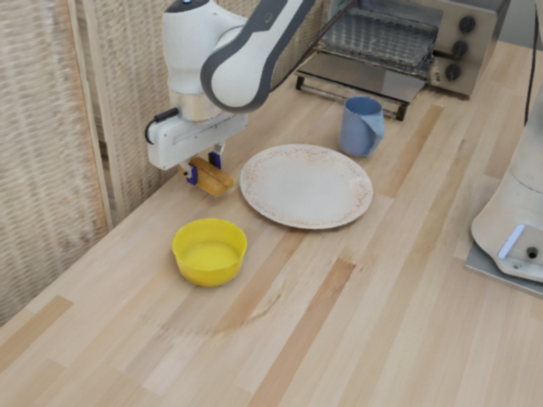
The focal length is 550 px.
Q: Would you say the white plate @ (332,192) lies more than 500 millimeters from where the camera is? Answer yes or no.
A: Yes
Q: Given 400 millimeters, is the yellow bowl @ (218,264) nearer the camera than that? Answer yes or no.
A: No
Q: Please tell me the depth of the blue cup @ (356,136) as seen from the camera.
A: 1126 millimeters
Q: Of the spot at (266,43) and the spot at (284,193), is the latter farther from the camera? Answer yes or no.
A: Yes
